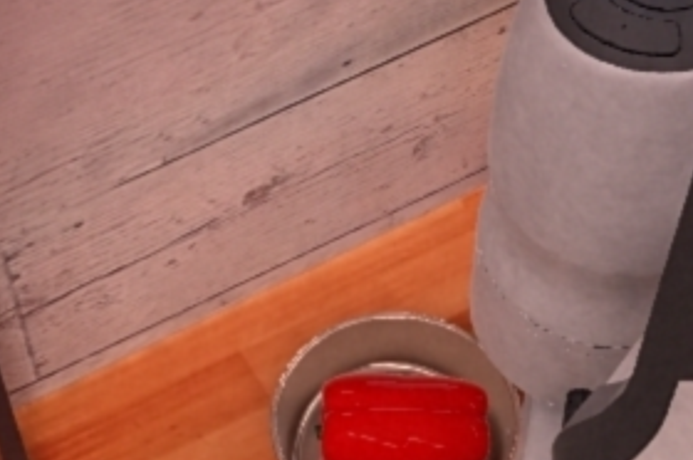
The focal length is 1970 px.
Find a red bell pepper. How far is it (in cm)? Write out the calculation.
Location: (431, 429)
Endpoints: (314, 430), (490, 430)
Span in the image = 490 - 314 = 176 px
Physical span ≈ 7.1 cm
Depth = focal length × physical span / span in the image = 1970 × 7.1 / 176 = 79.5 cm
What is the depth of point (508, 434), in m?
0.802
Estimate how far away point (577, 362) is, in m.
0.641
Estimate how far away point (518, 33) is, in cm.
55.4
